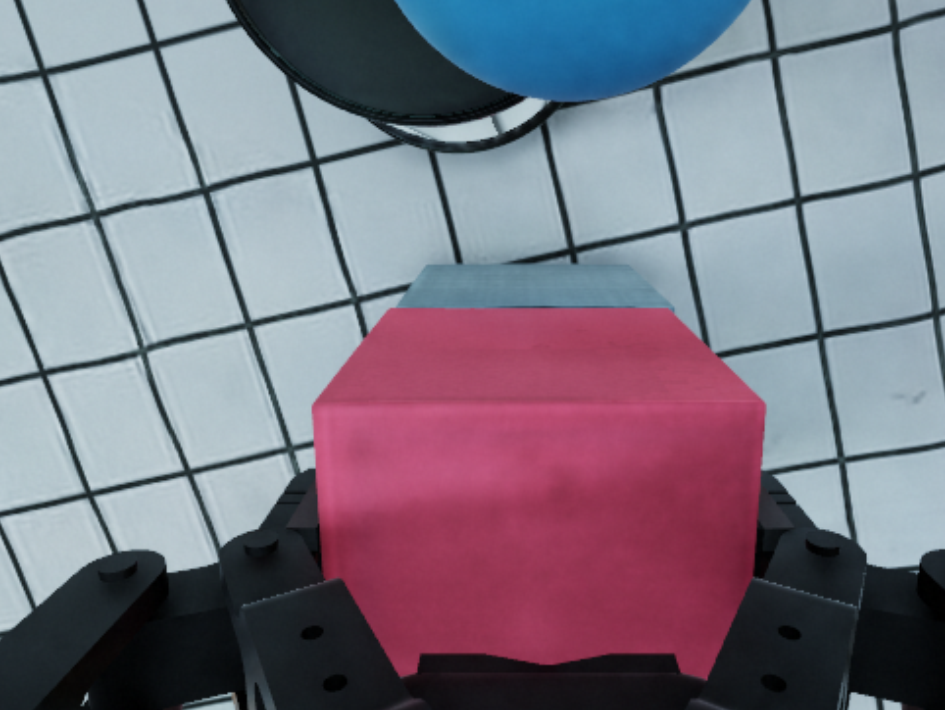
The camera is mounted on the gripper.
### how far forward must the claw go to be level with the light blue cube at (528, 285)
No need to be exact. Write numbers in words.
Six centimetres

### Work out whether, in its camera frame, the gripper shifts up or down to point straight at the light blue cube at (528, 285).
Up

